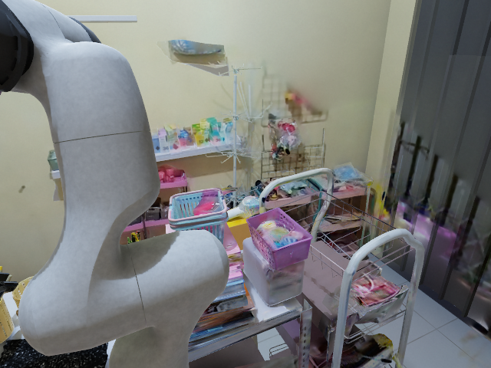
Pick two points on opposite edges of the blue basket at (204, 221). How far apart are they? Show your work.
Actual size: about 12.5 cm
Edges: (170, 225), (227, 215)
Size in the image = sqrt((227 - 170)^2 + (225 - 215)^2) = 58 px
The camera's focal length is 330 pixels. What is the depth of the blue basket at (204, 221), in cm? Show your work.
Depth = focal length * actual size / size in the image = 330 * 12.5 / 58 = 71.1 cm
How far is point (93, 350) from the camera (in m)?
0.736
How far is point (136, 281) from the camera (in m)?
0.381
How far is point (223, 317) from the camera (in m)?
0.763
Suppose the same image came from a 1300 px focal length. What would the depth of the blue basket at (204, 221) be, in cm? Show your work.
Depth = focal length * actual size / size in the image = 1300 * 12.5 / 58 = 280.2 cm
